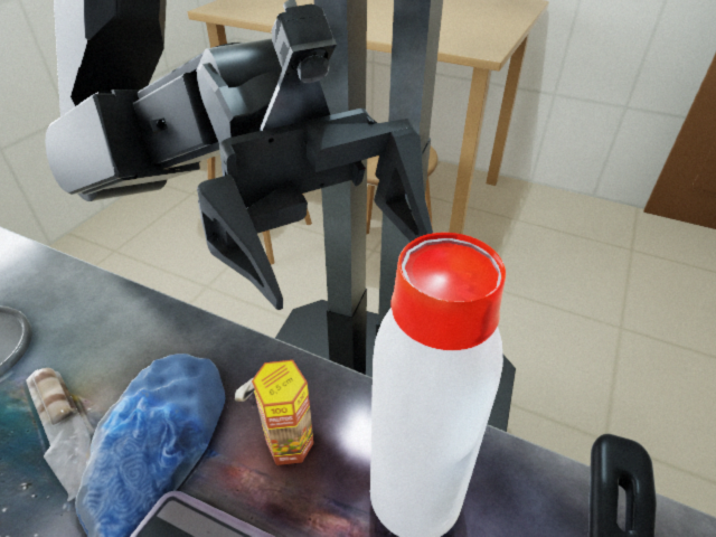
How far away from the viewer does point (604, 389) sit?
4.851 ft

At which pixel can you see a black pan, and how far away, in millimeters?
(614,468), 256 millimeters

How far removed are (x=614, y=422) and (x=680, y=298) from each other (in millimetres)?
642

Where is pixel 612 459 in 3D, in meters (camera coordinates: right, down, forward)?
(0.131, 0.098, 0.260)

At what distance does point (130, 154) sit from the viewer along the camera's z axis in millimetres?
494

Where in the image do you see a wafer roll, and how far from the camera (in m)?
(59, 422), 0.405 m

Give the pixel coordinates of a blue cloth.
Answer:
(134, 427)

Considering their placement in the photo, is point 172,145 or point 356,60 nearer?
point 172,145

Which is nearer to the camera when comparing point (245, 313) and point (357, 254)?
point (357, 254)

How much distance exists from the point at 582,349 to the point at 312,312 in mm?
871

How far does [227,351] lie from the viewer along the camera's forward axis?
0.468m

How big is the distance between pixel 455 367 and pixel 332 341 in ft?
2.435

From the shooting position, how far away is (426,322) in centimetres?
21.2

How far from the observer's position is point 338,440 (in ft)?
1.318

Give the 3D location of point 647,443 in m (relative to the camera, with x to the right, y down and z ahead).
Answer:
(0.777, 0.471, 1.351)

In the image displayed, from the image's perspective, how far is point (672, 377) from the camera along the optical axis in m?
1.511

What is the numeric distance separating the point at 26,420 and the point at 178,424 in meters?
0.139

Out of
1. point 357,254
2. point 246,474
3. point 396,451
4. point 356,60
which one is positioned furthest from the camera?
point 357,254

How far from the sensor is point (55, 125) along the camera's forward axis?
21.49 inches

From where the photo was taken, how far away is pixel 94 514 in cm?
34.5
